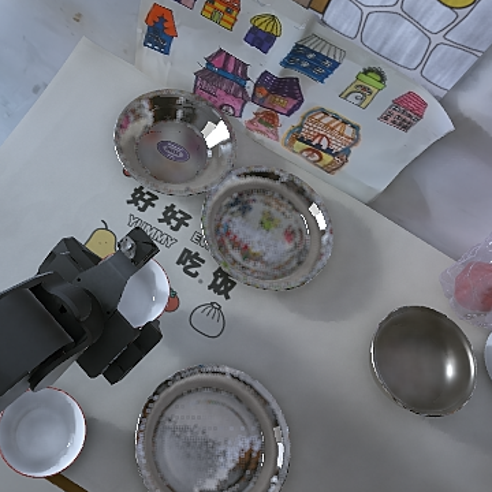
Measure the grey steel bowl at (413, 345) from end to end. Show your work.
True span: about 12.5 cm
Edges: (370, 343), (476, 378)
Span in the image = sqrt((476 - 370)^2 + (378 - 343)^2) = 112 px
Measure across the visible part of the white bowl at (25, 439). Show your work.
True span: about 8.5 cm
Edges: (6, 463), (77, 403)
Span in the image = sqrt((77 - 6)^2 + (463 - 403)^2) = 93 px
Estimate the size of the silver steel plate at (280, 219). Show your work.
True span: about 15.6 cm
Edges: (221, 182), (315, 276)
Span in the image = sqrt((315 - 221)^2 + (276 - 182)^2) = 133 px
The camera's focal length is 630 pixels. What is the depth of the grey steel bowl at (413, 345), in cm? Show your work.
Distance from the camera = focal length * true span / span in the image = 630 * 12.5 / 112 = 70.3 cm
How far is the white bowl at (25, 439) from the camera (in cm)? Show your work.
Distance from the camera = focal length * true span / span in the image = 630 * 8.5 / 93 = 57.6 cm
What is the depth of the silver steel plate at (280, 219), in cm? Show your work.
Distance from the camera = focal length * true span / span in the image = 630 * 15.6 / 133 = 73.9 cm
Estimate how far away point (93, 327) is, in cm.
54.2
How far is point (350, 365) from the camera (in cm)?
72.4
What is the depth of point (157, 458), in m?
0.650
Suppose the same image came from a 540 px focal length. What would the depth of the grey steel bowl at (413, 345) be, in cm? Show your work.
Distance from the camera = focal length * true span / span in the image = 540 * 12.5 / 112 = 60.3 cm
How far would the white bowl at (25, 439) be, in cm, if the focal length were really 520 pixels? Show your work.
Distance from the camera = focal length * true span / span in the image = 520 * 8.5 / 93 = 47.5 cm
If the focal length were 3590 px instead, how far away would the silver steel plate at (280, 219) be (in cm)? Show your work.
Distance from the camera = focal length * true span / span in the image = 3590 * 15.6 / 133 = 421.1 cm
